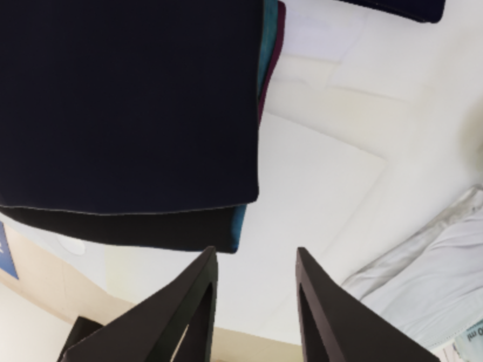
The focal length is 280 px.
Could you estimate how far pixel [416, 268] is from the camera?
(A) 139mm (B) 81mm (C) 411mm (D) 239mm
(D) 239mm

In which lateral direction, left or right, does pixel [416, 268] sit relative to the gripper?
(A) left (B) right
(B) right

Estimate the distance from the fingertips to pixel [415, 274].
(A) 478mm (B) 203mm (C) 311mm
(B) 203mm

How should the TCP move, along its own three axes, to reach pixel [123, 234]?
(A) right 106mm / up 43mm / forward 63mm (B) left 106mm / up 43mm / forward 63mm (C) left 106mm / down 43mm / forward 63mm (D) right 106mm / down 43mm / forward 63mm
(C) left 106mm / down 43mm / forward 63mm

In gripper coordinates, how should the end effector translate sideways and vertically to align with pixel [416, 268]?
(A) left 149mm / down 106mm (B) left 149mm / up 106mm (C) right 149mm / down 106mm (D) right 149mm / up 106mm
(C) right 149mm / down 106mm

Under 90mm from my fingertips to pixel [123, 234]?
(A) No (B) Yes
(A) No

